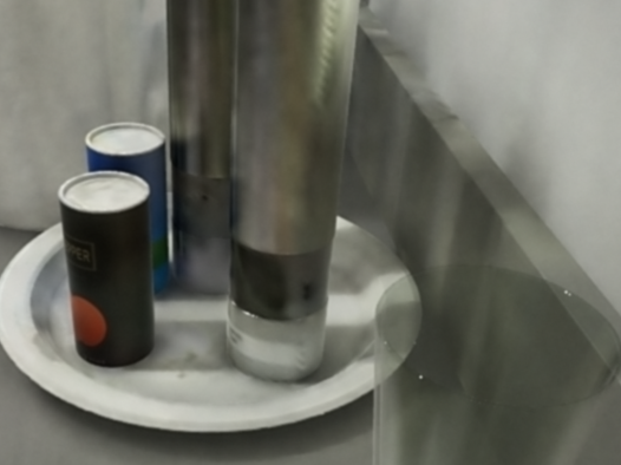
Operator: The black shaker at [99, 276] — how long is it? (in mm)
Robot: 97 millimetres
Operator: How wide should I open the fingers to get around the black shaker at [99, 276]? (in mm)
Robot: 40 millimetres
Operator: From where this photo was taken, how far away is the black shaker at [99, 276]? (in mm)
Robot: 375 millimetres
